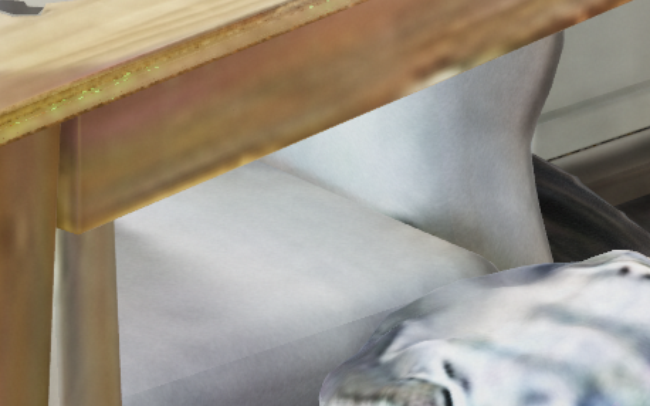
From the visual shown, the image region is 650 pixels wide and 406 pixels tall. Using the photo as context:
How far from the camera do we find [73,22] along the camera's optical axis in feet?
7.115

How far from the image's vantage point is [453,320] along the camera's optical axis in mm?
2987

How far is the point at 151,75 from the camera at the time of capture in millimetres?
2139

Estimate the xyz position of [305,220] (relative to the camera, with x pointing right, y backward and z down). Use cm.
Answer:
(-1.1, -332.7, 1.0)

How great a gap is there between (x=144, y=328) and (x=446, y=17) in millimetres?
877

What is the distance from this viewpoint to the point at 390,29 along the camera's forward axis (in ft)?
7.518

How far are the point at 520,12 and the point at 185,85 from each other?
0.205 meters

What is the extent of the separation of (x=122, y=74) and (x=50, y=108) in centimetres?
3.9

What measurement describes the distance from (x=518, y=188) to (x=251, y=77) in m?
1.167

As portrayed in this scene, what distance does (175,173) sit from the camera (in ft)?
7.249

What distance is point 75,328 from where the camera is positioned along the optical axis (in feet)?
9.395

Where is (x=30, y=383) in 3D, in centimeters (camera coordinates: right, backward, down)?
(-11.0, -218.6, 6.7)

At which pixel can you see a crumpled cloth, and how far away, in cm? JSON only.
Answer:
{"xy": [527, 378], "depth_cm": 290.6}

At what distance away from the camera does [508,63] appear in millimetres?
3360

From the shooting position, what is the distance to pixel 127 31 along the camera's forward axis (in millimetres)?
2160
